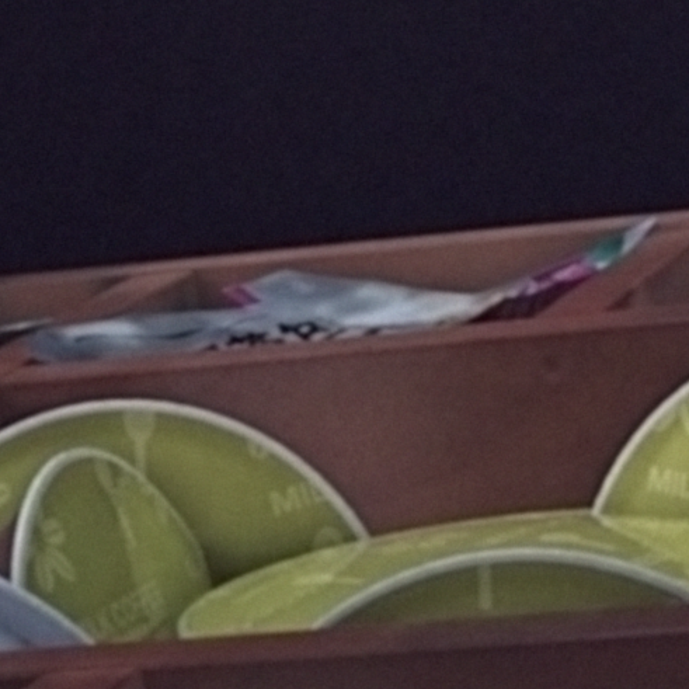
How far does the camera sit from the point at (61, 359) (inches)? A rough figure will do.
Estimated at 19 inches.

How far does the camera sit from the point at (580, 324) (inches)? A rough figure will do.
Estimated at 18 inches.

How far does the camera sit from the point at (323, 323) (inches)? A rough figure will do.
Estimated at 20 inches.

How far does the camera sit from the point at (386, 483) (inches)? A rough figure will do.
Estimated at 18 inches.

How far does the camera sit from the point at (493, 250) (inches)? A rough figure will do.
Estimated at 21 inches.

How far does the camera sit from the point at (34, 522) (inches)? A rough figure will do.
Estimated at 16 inches.

